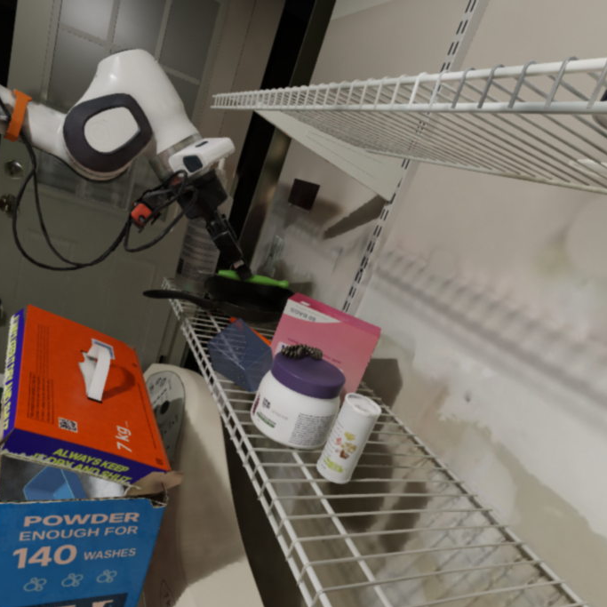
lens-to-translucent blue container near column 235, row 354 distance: 58.8 cm
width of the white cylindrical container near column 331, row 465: 3.9 cm
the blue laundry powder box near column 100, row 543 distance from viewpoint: 47.0 cm
